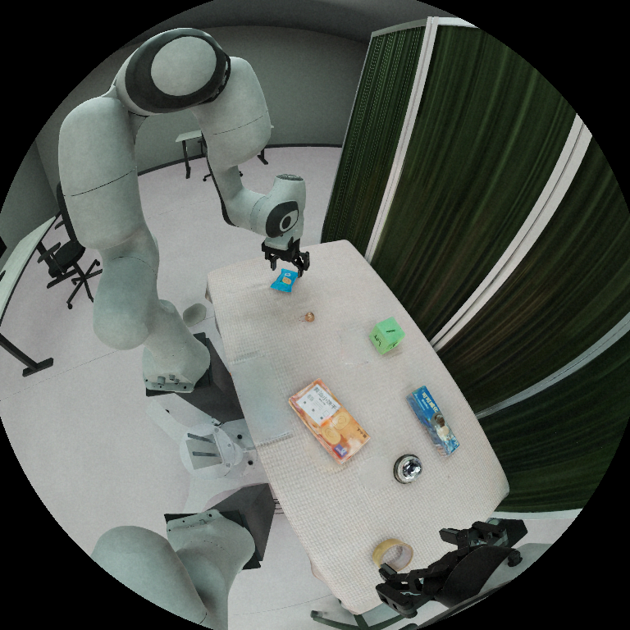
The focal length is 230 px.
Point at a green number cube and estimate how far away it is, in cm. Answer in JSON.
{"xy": [392, 333], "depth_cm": 62.7}
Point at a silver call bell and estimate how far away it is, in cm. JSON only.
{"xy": [408, 474], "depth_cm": 42.9}
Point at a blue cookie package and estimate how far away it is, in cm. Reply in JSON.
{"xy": [437, 437], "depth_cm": 48.9}
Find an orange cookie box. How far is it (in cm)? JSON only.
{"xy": [336, 442], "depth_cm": 47.3}
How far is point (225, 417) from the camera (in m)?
0.937
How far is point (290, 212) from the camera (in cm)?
47.2
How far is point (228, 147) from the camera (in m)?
0.260
